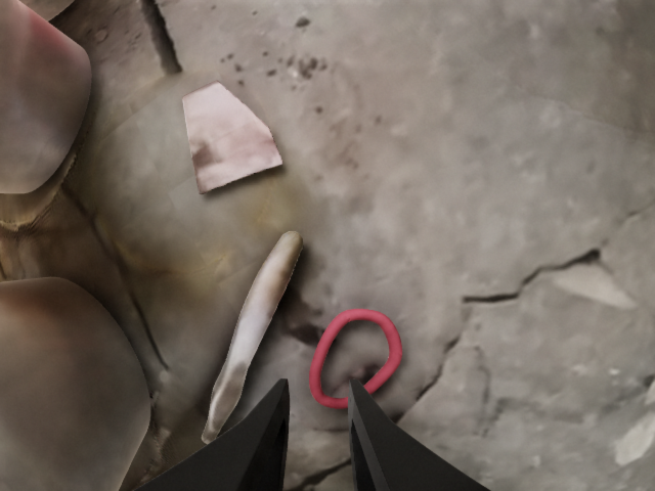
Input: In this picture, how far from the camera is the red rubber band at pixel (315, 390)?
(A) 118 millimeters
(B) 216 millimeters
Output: A
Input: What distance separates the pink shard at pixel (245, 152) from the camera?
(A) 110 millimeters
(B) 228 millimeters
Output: A
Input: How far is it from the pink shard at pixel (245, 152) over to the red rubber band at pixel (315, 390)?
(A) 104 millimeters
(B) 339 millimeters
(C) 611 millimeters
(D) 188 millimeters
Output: A
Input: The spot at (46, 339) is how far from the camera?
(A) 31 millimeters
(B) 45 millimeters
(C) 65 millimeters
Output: C
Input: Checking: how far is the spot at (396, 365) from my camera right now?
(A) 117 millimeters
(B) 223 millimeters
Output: A
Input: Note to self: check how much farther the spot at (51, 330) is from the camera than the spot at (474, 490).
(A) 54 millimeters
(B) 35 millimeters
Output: B
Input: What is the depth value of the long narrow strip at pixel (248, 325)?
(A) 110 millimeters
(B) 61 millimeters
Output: A
